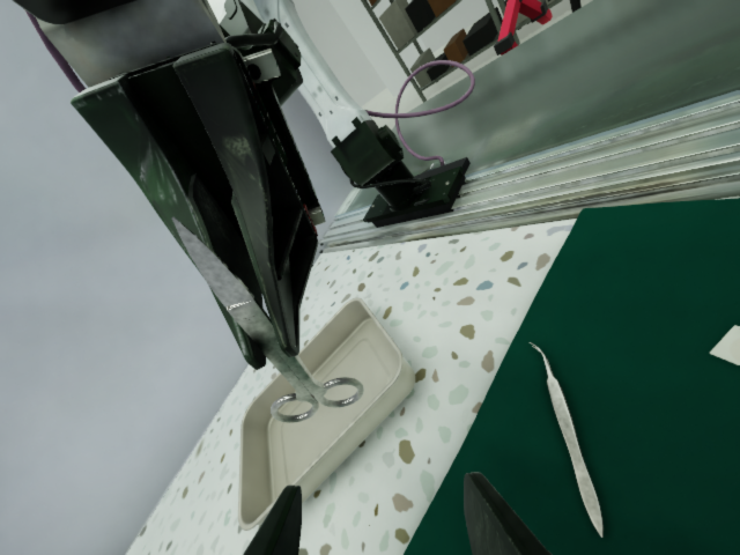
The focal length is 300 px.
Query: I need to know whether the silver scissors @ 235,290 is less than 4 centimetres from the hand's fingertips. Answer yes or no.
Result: No.
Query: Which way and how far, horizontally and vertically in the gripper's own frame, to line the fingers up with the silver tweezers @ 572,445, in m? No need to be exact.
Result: Right: 0.13 metres, down: 0.04 metres.
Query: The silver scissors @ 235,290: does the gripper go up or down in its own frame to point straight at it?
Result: Up.
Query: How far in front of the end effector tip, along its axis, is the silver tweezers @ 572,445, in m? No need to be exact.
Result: 0.11 metres.
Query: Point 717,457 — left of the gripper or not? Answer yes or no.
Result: No.
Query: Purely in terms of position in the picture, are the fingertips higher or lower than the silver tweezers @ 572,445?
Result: Lower.
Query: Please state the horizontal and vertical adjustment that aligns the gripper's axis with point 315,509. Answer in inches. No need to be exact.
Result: Left: 2 inches, down: 6 inches.
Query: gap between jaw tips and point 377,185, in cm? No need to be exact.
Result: 44 centimetres.
